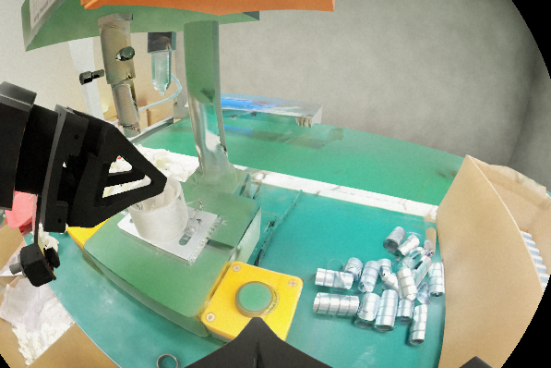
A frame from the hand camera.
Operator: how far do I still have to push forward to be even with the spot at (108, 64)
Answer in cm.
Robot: 1.4 cm
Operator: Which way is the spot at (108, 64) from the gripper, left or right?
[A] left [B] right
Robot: A
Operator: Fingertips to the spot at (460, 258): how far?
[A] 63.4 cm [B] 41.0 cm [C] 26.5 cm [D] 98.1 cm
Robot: C
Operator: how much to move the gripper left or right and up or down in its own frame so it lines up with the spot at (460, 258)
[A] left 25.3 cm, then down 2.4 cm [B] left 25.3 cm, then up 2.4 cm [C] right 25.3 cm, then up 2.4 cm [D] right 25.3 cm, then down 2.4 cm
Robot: D
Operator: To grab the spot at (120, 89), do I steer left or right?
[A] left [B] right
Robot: A
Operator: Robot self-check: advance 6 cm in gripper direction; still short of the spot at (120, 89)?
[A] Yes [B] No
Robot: B
